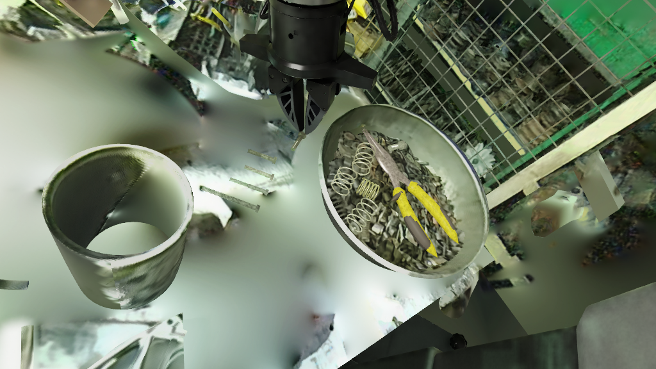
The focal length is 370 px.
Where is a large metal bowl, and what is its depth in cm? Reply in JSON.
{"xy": [451, 163], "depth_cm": 55.1}
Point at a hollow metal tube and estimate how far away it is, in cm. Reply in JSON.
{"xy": [139, 189], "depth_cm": 31.3}
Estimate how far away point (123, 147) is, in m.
0.26
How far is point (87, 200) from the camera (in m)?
0.29
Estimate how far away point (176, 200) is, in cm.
29.9
